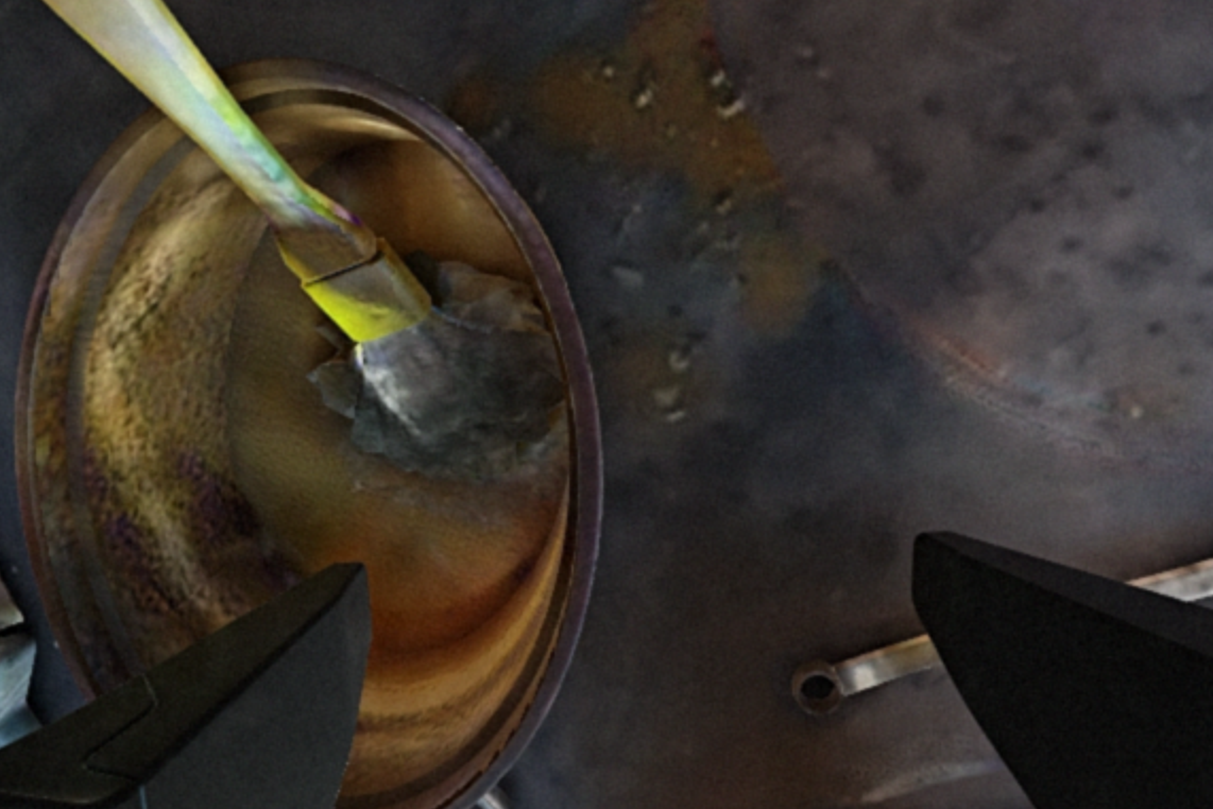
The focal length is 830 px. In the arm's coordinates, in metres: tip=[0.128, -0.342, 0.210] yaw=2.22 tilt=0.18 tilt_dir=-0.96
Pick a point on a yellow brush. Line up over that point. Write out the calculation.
Yellow brush: pixel (445, 368)
Where the gripper would land: (660, 379)
Error right in the picture ≈ -0.051 m
Error up in the picture ≈ 0.009 m
Picture right, in the arm's axes = (cos(yaw), sin(yaw)) = (cos(2.22), sin(2.22)) = (-0.605, 0.797)
Picture up, in the arm's axes = (-sin(yaw), cos(yaw)) = (-0.797, -0.605)
Move = error right · picture right + error up · picture up = -0.051 · (-0.605, 0.797) + 0.009 · (-0.797, -0.605) = (0.024, -0.046) m
Target = tip + move = (0.128, -0.342) + (0.024, -0.046) = (0.152, -0.388) m
Length of the move = √(0.024² + (-0.046)²) = 0.052 m
Lined up before moving (within 0.02 m)? 0.052 ≥ 0.02, so no
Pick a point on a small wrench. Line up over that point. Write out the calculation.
Small wrench: pixel (901, 659)
Where the gripper would land: (660, 379)
Error right in the picture ≈ 0.061 m
Error up in the picture ≈ -0.074 m
Picture right, in the arm's axes = (cos(yaw), sin(yaw)) = (cos(2.22), sin(2.22)) = (-0.605, 0.797)
Picture up, in the arm's axes = (-sin(yaw), cos(yaw)) = (-0.797, -0.605)
Move = error right · picture right + error up · picture up = 0.061 · (-0.605, 0.797) + (-0.074) · (-0.797, -0.605) = (0.022, 0.093) m
Target = tip + move = (0.128, -0.342) + (0.022, 0.093) = (0.150, -0.249) m
Length of the move = √(0.022² + 0.093²) = 0.096 m
Lined up before moving (within 0.02 m)? 0.096 ≥ 0.02, so no
